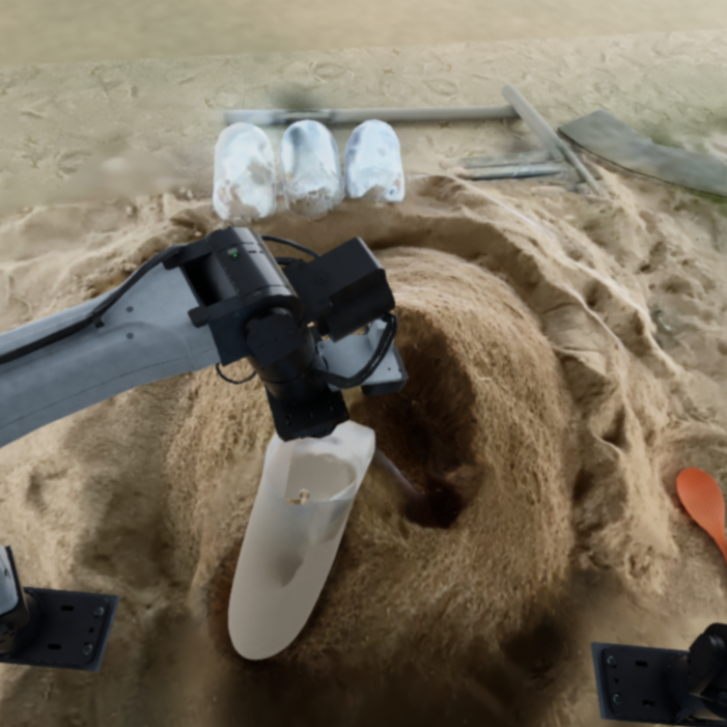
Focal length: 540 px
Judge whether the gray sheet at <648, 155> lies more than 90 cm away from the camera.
Yes.

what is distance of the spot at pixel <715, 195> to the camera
Approximately 137.3 cm.

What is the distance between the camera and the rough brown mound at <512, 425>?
Approximately 82.0 cm.

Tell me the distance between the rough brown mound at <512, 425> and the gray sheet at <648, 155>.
Approximately 103.3 cm.

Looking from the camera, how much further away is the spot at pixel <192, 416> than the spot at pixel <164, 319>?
Approximately 53.4 cm.

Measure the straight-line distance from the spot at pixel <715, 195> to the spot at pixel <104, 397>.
Approximately 153.8 cm.

